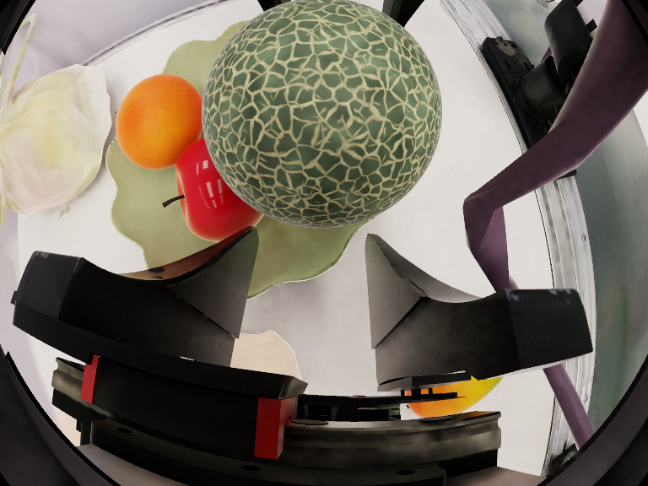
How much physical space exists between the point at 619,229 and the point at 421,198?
1.198ft

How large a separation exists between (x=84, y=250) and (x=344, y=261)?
288 millimetres

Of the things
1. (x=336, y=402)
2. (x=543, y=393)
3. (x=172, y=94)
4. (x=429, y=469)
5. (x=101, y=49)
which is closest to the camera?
(x=429, y=469)

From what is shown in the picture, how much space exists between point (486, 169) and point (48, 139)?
1.441 ft

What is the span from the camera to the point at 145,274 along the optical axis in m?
0.07

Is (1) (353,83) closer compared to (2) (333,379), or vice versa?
(1) (353,83)

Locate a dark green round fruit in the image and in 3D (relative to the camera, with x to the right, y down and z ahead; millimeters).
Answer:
(302,135), at (-7, -36, 87)

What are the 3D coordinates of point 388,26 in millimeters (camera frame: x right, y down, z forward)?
(25, -85, 82)

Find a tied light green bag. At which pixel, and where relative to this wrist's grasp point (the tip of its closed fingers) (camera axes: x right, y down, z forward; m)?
(52,173), offset (-0.255, -0.059, 0.022)

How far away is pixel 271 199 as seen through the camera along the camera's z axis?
0.364 ft

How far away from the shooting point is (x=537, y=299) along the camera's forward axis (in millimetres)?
34

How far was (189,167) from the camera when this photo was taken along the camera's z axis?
5.96 inches

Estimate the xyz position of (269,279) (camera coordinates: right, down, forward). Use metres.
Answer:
(-0.036, 0.024, 0.176)

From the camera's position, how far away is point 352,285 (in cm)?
23.0

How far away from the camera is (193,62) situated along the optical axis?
190mm

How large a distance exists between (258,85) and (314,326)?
0.19m

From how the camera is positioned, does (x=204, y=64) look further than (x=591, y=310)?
No

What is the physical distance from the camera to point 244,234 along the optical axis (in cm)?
13.2

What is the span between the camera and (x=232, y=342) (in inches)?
4.85
